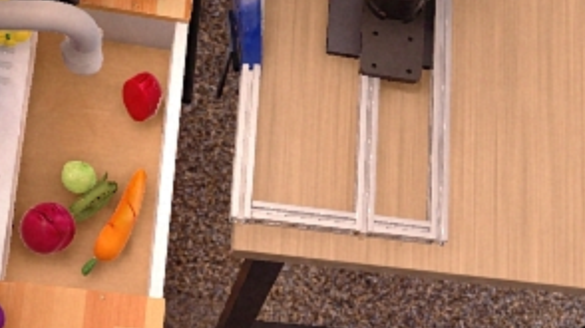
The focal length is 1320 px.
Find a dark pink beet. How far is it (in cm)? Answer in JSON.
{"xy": [48, 237], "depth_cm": 135.9}
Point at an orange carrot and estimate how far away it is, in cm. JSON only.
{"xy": [110, 237], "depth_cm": 139.1}
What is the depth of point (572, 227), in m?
1.485
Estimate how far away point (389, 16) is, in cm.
146.5
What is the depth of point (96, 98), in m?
1.470
